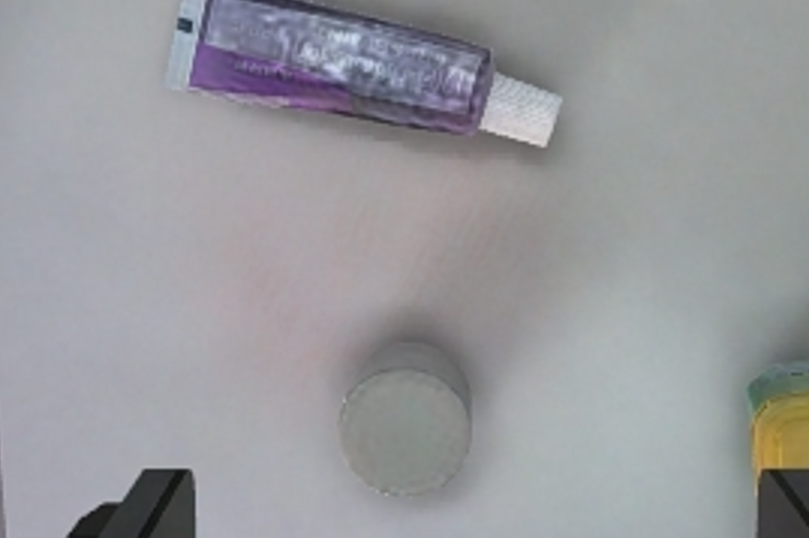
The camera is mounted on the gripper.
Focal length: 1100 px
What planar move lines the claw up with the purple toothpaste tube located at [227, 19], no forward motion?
9.6 cm left, 7.6 cm up
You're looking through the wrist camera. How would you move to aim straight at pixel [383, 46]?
2.9 cm left, 6.5 cm up
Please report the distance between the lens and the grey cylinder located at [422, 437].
44.1 cm
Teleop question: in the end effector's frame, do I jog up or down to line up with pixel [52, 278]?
down
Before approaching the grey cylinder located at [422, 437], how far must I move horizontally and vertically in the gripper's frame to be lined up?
1.4 cm left, 9.0 cm down
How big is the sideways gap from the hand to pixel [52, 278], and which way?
17.5 cm left
